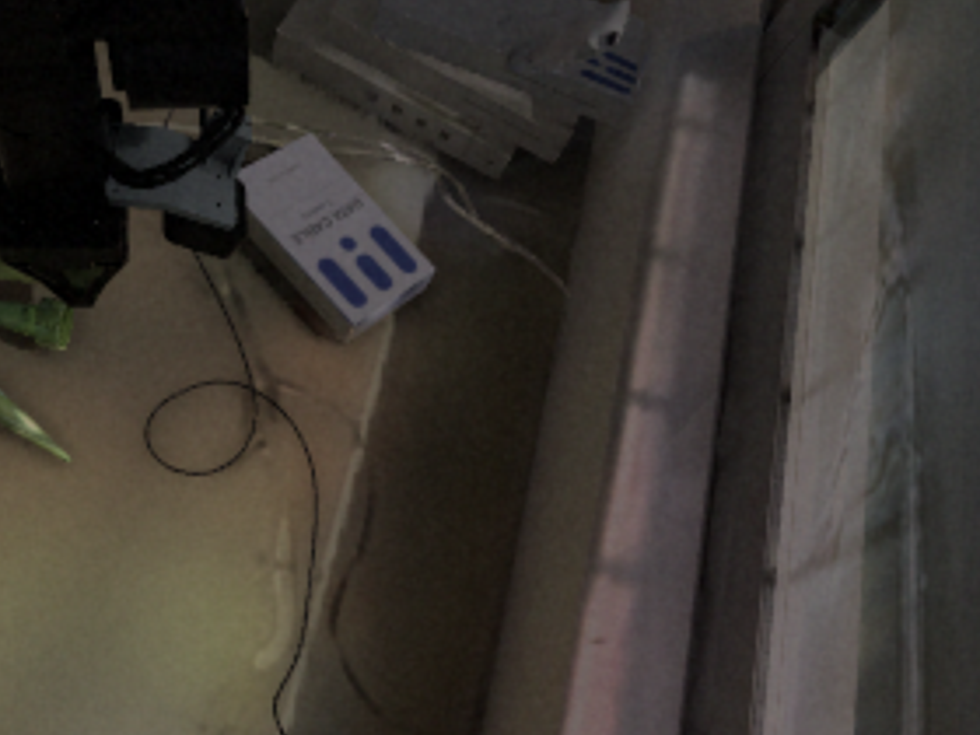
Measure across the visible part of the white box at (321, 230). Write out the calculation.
Physical size ≈ 14.4 cm
Endpoints: (258, 161), (394, 310)
Size in pixels = √((394 - 258)² + (310 - 161)²) = 202 px
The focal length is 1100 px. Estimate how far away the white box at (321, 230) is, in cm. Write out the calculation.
Distance from the camera = focal length · physical size / size in pixels = 1100 · 14.4 / 202 = 78.4 cm
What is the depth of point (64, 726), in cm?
64.4
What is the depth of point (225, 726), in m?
0.670
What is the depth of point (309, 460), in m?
0.721
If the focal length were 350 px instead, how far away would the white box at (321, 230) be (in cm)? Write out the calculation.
Distance from the camera = focal length · physical size / size in pixels = 350 · 14.4 / 202 = 25.0 cm
